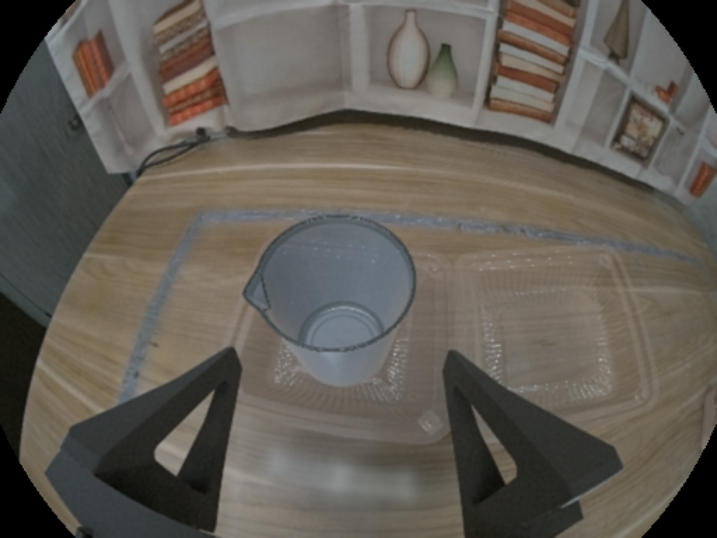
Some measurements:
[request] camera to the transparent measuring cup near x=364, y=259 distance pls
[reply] 16.0 centimeters
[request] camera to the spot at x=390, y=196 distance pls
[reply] 29.6 centimeters
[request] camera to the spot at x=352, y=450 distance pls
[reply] 15.2 centimeters
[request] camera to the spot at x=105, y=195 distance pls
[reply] 114.5 centimeters
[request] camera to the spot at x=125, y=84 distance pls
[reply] 27.0 centimeters
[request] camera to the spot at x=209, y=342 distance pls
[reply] 19.4 centimeters
